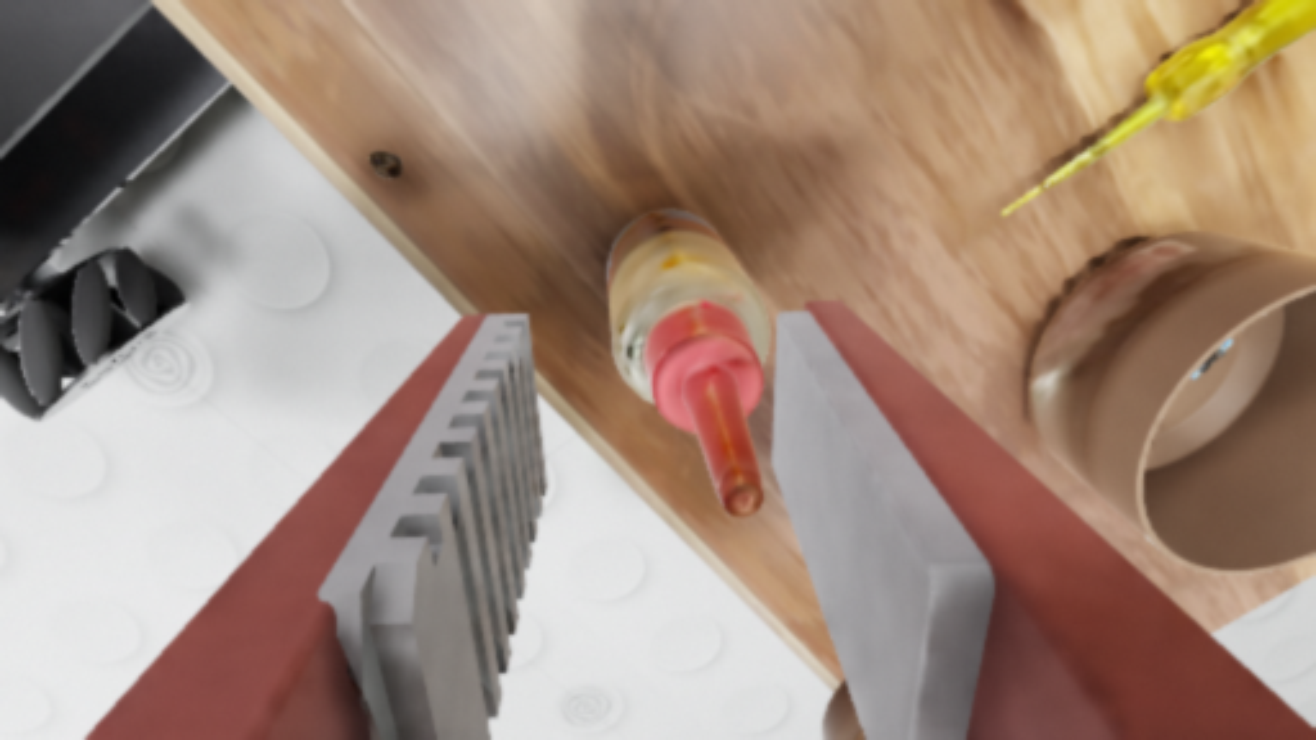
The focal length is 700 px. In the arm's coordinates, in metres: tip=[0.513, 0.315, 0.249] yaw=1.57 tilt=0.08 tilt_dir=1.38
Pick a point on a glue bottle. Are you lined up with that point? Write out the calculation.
Glue bottle: pixel (684, 263)
Spot straight below the gripper: (605, 178)
Error right in the picture: about 0.016 m
Error up in the picture: about -0.012 m
Picture right, in the arm's axes = (cos(yaw), sin(yaw)) = (cos(1.57), sin(1.57)) = (0.001, 1.000)
Picture up, in the arm's axes = (-sin(yaw), cos(yaw)) = (-1.000, 0.001)
Move = error right * picture right + error up * picture up = 0.016 * (0.001, 1.000) + (-0.012) * (-1.000, 0.001) = (0.012, 0.016) m
Target = tip + move = (0.513, 0.315) + (0.012, 0.016) = (0.525, 0.331) m
Distance to move = sqrt(0.012^2 + 0.016^2) = 0.02000 m
Lined up (within 0.02 m)? 0.02000 >= 0.02, so no
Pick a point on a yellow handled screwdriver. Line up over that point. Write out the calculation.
Yellow handled screwdriver: pixel (1196, 91)
Spot straight below the gripper: (605, 178)
Error right in the picture: about 0.171 m
Error up in the picture: about 0.018 m
Picture right, in the arm's axes = (cos(yaw), sin(yaw)) = (cos(1.57), sin(1.57)) = (0.001, 1.000)
Picture up, in the arm's axes = (-sin(yaw), cos(yaw)) = (-1.000, 0.001)
Move = error right * picture right + error up * picture up = 0.171 * (0.001, 1.000) + 0.018 * (-1.000, 0.001) = (-0.018, 0.171) m
Target = tip + move = (0.513, 0.315) + (-0.018, 0.171) = (0.495, 0.486) m
Distance to move = sqrt((-0.018)^2 + 0.171^2) = 0.172 m
Lined up to begin with (within 0.02 m)? 0.172 >= 0.02, so no
